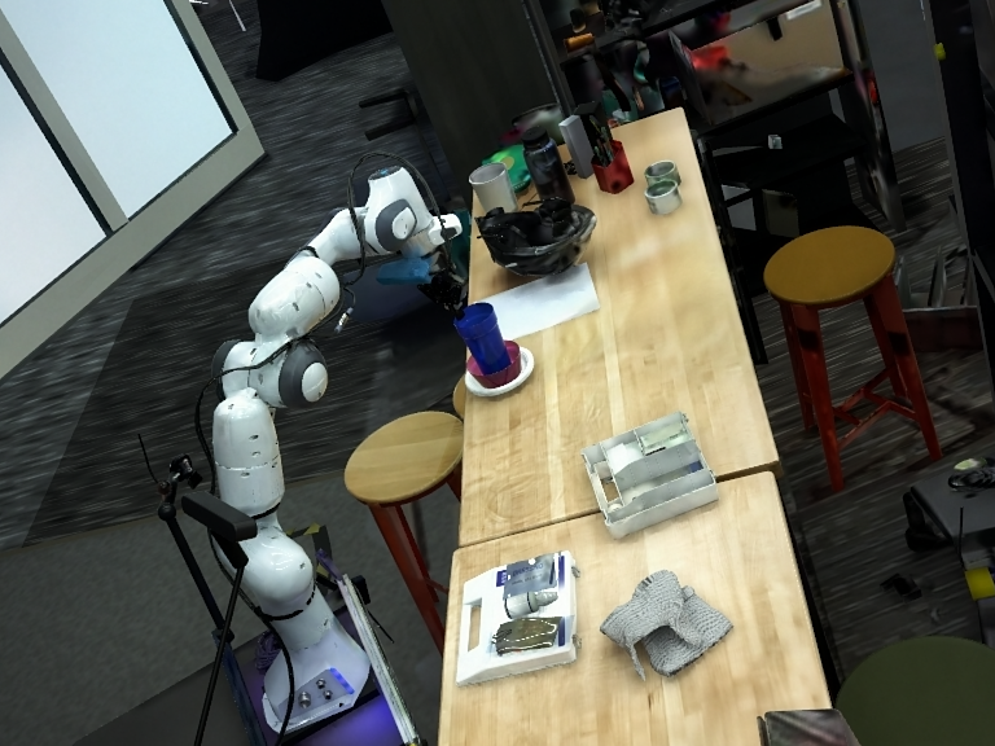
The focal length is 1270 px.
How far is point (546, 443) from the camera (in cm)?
247.6
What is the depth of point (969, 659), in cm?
214.7
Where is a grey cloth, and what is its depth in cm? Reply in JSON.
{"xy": [666, 610], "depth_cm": 193.7}
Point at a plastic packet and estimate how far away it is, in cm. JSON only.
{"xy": [557, 631], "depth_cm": 202.5}
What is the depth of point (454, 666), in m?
2.09
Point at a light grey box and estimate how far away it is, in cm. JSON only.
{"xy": [683, 479], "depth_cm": 218.5}
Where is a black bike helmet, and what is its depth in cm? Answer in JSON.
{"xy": [569, 236], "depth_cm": 286.0}
